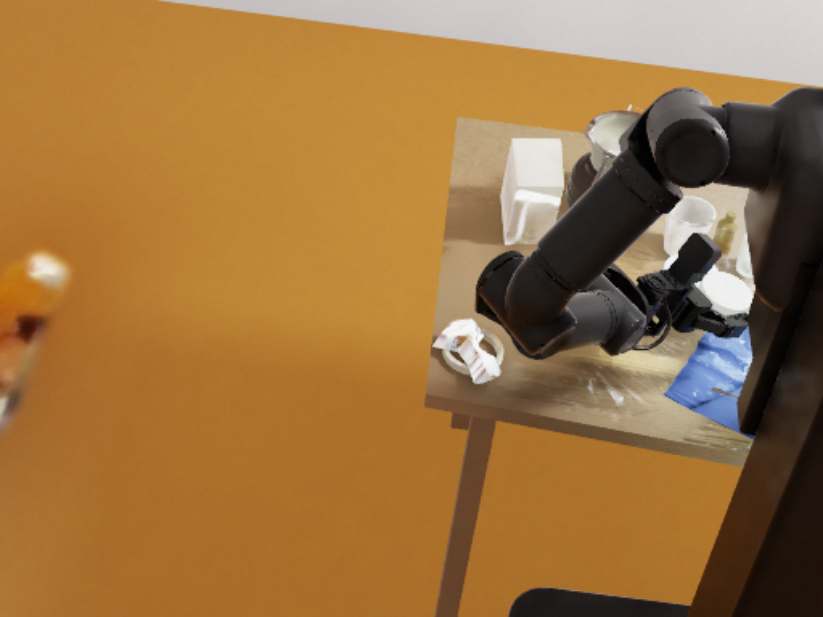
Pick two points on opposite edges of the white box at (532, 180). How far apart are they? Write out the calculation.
Real size ≈ 18.1 cm
Edges: (532, 138), (532, 243)
Apparent size = 243 − 138 = 105 px
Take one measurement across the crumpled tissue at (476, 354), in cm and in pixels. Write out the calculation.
Real size ≈ 11.6 cm
Edges: (446, 327), (499, 375)
Apparent size = √((499 − 446)² + (375 − 327)²) = 72 px
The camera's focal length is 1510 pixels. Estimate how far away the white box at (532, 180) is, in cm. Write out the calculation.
Depth = focal length × real size / apparent size = 1510 × 18.1 / 105 = 260.3 cm
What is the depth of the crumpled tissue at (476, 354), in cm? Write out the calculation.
Depth = focal length × real size / apparent size = 1510 × 11.6 / 72 = 243.3 cm
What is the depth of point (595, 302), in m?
2.072
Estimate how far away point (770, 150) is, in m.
1.740
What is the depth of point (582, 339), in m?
2.040
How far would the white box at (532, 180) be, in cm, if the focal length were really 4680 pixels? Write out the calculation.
Depth = focal length × real size / apparent size = 4680 × 18.1 / 105 = 806.7 cm
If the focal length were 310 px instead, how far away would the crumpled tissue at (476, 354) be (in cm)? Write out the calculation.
Depth = focal length × real size / apparent size = 310 × 11.6 / 72 = 49.9 cm
